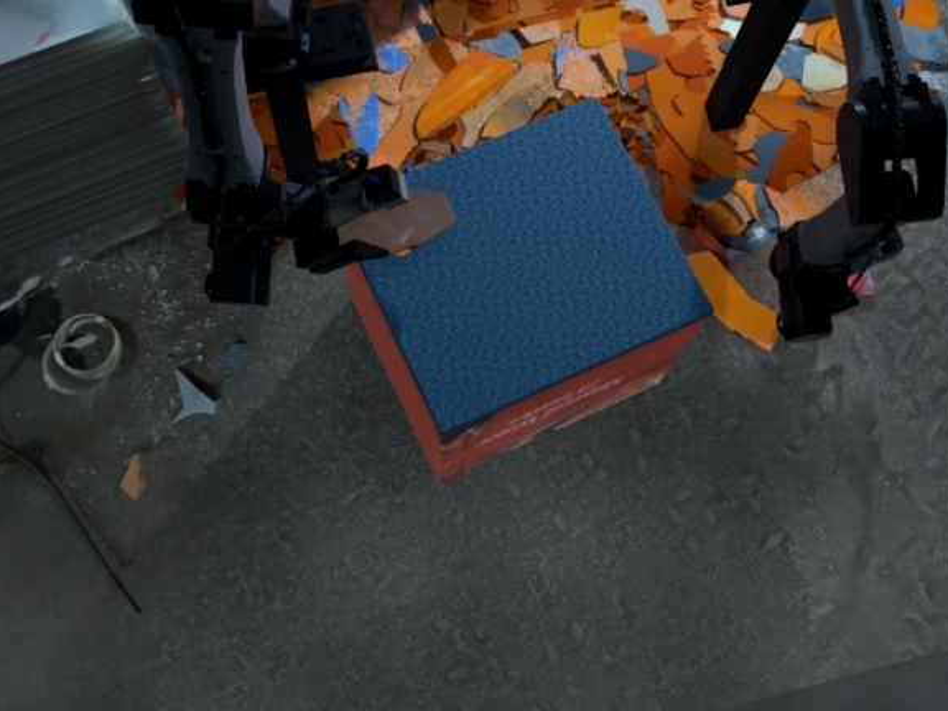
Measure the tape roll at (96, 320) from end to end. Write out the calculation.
Real size ≈ 9.2 cm
Edges: (63, 322), (111, 371)
Size in pixels = √((111 - 63)² + (371 - 322)²) = 69 px
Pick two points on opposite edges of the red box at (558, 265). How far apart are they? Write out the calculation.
Real size ≈ 39.9 cm
Edges: (377, 351), (662, 216)
Size in pixels = √((662 - 377)² + (351 - 216)²) = 315 px
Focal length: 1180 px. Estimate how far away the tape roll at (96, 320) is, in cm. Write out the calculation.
Distance from the camera = focal length · real size / size in pixels = 1180 · 9.2 / 69 = 157.3 cm
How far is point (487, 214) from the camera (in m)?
1.367
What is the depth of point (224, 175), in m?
1.002
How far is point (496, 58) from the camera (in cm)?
174.1
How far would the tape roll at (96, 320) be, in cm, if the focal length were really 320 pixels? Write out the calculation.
Distance from the camera = focal length · real size / size in pixels = 320 · 9.2 / 69 = 42.7 cm
